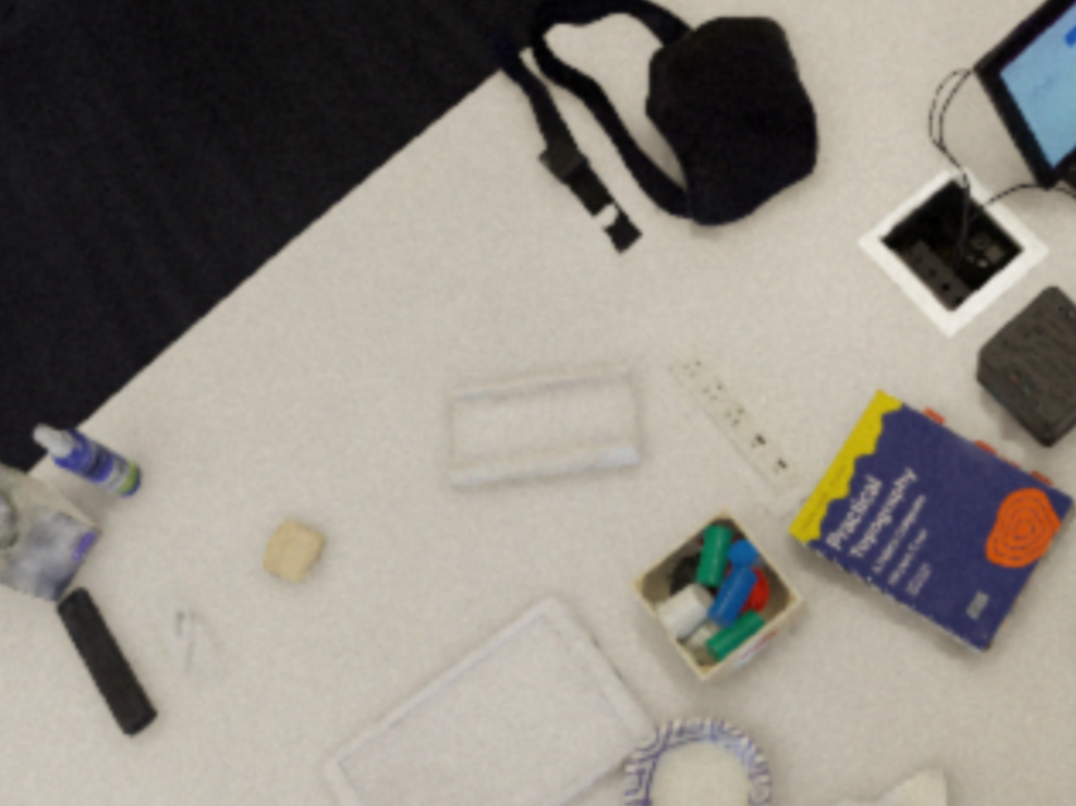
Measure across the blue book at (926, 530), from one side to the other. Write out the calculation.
Real size ~ 19.5 cm
Edges: (885, 597), (982, 440)
Apparent size = sqrt((982 - 885)**2 + (597 - 440)**2) = 185 px
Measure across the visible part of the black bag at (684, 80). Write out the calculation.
Real size ~ 23.9 cm
Edges: (611, 142), (760, 17)
Apparent size = sqrt((760 - 611)**2 + (142 - 17)**2) = 194 px
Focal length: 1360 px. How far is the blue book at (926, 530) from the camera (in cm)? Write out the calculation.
Distance = focal length * real size / apparent size = 1360 * 19.5 / 185 = 143.4 cm
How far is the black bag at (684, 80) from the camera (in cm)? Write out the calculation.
Distance = focal length * real size / apparent size = 1360 * 23.9 / 194 = 167.5 cm
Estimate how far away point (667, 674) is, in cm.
138.6
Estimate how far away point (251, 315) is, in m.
1.690
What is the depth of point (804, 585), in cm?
139.4
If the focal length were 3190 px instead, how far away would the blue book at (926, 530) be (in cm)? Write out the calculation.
Distance = focal length * real size / apparent size = 3190 * 19.5 / 185 = 336.2 cm
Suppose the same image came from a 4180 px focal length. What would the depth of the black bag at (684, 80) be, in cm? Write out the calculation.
Distance = focal length * real size / apparent size = 4180 * 23.9 / 194 = 515.0 cm
